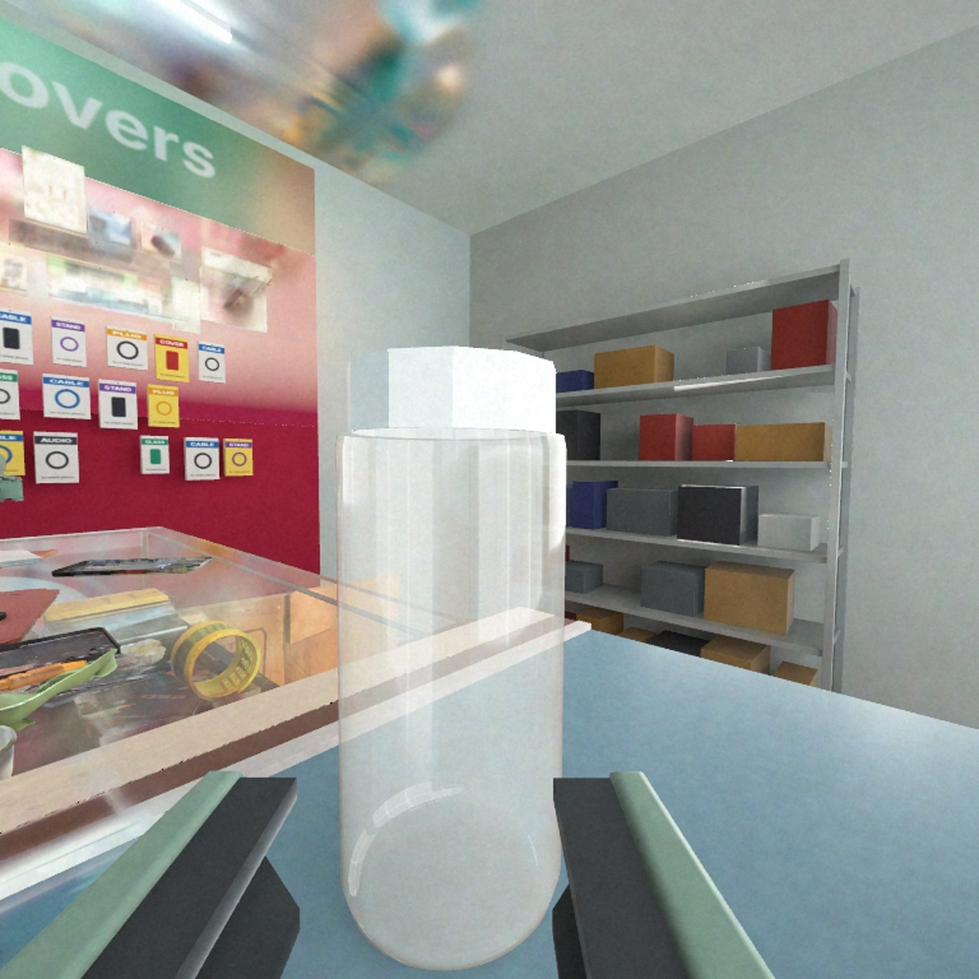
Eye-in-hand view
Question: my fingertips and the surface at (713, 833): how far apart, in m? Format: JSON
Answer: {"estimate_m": 0.154}

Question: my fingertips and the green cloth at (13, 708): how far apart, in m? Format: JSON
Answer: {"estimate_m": 0.270}

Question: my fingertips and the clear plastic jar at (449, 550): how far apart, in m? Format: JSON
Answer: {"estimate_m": 0.059}

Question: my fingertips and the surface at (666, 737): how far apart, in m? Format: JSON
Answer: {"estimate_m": 0.200}

